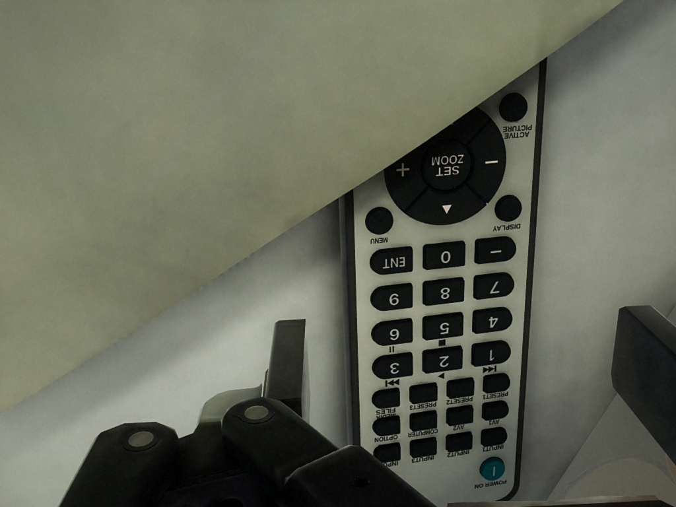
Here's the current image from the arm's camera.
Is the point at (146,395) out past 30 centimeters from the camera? No
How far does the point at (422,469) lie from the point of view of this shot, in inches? 7.7 inches
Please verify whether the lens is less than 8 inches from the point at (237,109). Yes
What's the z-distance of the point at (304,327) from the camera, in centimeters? 15.4 centimeters
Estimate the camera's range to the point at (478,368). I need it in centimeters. 18.8 centimeters
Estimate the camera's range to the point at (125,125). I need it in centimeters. 13.0 centimeters
